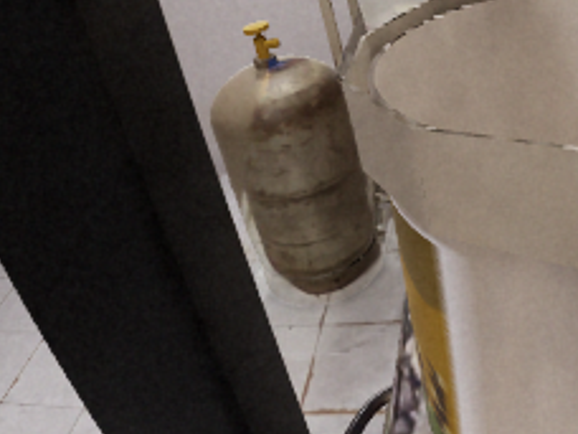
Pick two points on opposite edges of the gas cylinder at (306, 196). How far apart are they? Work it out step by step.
True size ≈ 77.4 cm
Endpoints: (249, 25), (340, 299)
Apparent size = √((340 − 249)² + (299 − 25)²) = 289 px
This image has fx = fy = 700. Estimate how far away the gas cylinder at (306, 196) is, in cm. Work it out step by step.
Depth = focal length × true size / apparent size = 700 × 77.4 / 289 = 187.5 cm
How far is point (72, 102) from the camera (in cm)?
47.9
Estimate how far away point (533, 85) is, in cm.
25.5
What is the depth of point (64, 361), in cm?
64.6
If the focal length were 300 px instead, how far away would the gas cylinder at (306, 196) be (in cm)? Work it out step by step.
Depth = focal length × true size / apparent size = 300 × 77.4 / 289 = 80.3 cm
